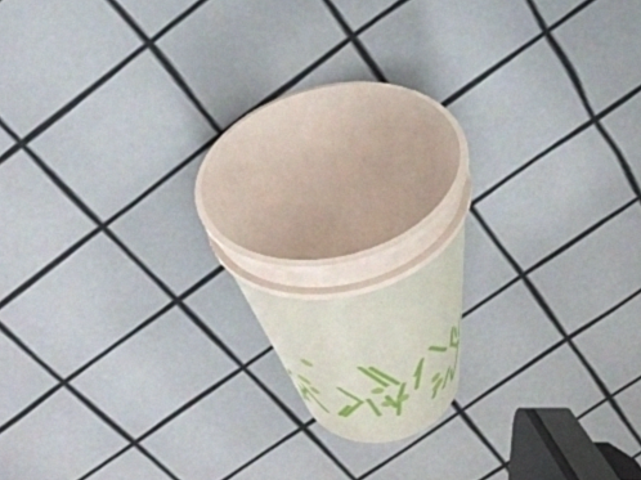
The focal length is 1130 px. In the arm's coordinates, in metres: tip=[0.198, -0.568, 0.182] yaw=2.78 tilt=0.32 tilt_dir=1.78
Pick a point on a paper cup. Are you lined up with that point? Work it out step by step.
Paper cup: pixel (363, 228)
Where the gripper would land: (105, 31)
Offset right in the picture ≈ 0.079 m
Offset up in the picture ≈ -0.071 m
Picture right, in the arm's axes = (cos(yaw), sin(yaw)) = (cos(2.78), sin(2.78)) = (-0.935, 0.354)
Picture up, in the arm's axes = (-sin(yaw), cos(yaw)) = (-0.354, -0.935)
Move = offset right * picture right + offset up * picture up = 0.079 * (-0.935, 0.354) + (-0.071) * (-0.354, -0.935) = (-0.049, 0.094) m
Target = tip + move = (0.198, -0.568) + (-0.049, 0.094) = (0.149, -0.474) m
Length of the move = sqrt((-0.049)^2 + 0.094^2) = 0.106 m
Lined up (within 0.02 m)? 0.106 >= 0.02, so no
